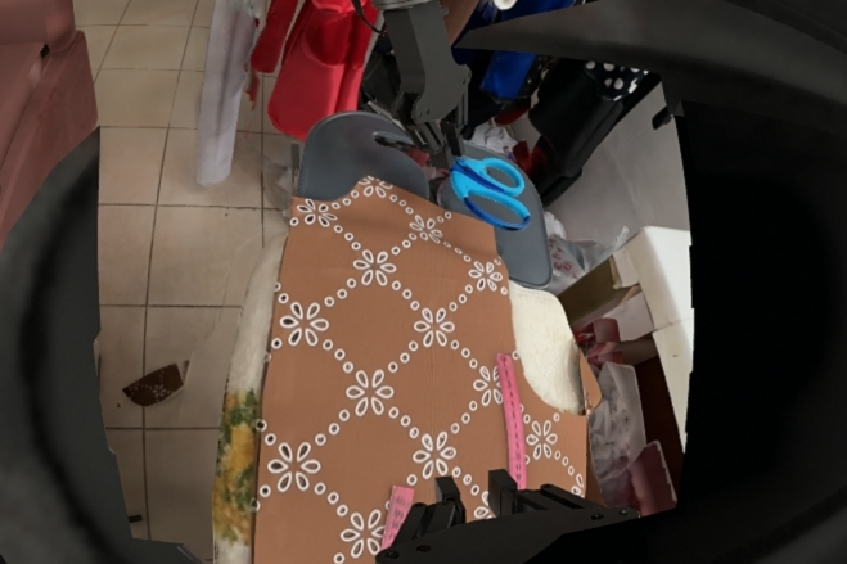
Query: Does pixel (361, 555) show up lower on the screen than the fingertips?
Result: Yes.
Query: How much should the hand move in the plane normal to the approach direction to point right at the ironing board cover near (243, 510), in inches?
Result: Left: 5 in and down: 2 in.
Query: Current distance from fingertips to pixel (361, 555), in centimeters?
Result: 15 cm.
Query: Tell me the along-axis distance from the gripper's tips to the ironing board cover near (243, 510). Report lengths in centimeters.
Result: 9 cm.
